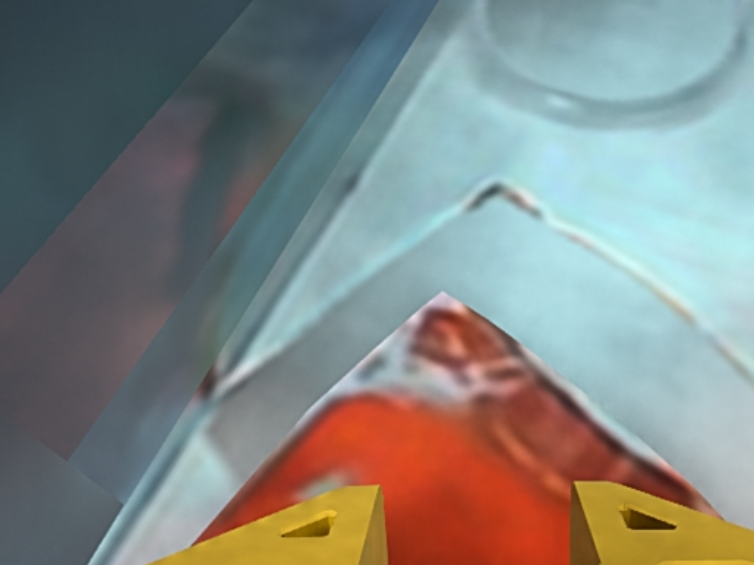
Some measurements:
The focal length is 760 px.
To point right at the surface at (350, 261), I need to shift 2.3cm to the left and 0.0cm up.
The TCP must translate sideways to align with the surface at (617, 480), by 2.2cm to the right.
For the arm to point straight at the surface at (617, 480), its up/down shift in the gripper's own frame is 1.7cm down.
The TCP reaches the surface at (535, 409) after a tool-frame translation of 1.0cm to the right, 1.2cm down and 3.4cm forward.
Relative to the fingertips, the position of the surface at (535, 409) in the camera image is higher.
